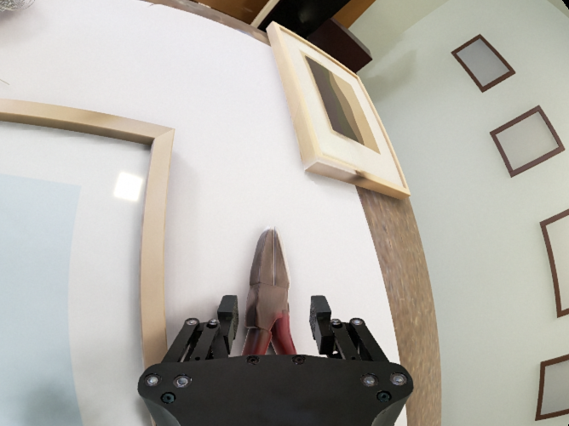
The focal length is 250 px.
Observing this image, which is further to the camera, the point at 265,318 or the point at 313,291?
the point at 313,291

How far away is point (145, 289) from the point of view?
97 millimetres

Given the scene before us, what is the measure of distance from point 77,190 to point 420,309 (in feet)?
1.258

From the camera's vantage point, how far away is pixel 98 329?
81mm

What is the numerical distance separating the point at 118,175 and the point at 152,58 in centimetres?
12.7

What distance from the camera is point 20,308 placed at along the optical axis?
58 millimetres

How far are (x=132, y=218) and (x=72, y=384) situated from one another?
0.292 ft

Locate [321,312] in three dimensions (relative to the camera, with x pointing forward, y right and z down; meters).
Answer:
(0.115, 0.019, 0.049)

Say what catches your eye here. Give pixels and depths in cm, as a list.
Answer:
- red black pliers (261, 294): 13.9 cm

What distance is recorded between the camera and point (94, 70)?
0.126m

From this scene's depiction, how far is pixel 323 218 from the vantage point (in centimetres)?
22.2

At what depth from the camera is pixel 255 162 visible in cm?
19.4

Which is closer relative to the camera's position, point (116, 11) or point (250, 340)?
point (250, 340)

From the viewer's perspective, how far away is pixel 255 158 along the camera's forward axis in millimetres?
196

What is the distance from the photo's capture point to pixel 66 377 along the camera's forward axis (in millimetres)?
61

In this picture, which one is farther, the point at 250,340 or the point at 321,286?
the point at 321,286

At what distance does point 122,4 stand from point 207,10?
4.71 inches

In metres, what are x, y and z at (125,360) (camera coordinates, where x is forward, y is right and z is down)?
(0.083, -0.072, 0.067)
